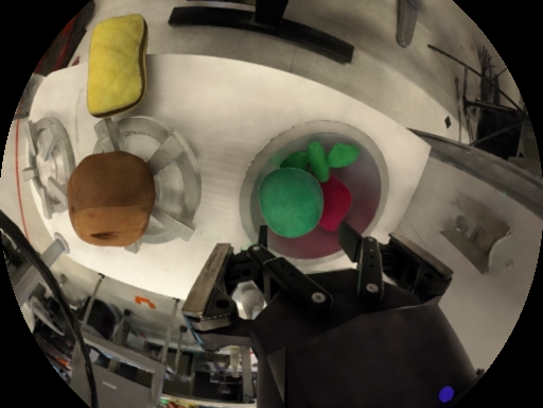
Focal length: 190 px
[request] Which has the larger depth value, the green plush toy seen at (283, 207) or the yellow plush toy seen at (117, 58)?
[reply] green plush toy
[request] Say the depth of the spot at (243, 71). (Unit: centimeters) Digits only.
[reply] 12.4
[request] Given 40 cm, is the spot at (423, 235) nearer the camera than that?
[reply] yes
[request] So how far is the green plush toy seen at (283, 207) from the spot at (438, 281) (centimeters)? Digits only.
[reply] 12.8
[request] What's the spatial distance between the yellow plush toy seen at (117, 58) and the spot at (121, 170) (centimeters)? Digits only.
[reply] 7.9
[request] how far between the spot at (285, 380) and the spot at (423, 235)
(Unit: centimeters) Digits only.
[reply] 22.2
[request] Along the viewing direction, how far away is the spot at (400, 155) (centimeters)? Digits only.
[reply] 16.9
